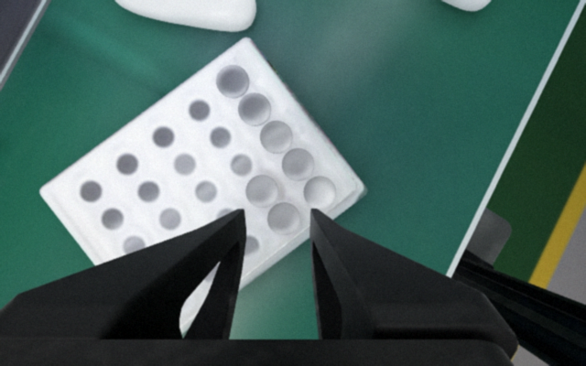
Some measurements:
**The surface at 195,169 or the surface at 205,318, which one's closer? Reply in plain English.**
The surface at 205,318 is closest.

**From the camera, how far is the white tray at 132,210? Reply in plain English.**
It's 160 millimetres away.

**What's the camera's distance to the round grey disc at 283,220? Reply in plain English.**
The camera is 160 millimetres from the round grey disc at 283,220.

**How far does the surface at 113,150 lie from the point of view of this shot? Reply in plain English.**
It's roughly 160 millimetres from the lens.

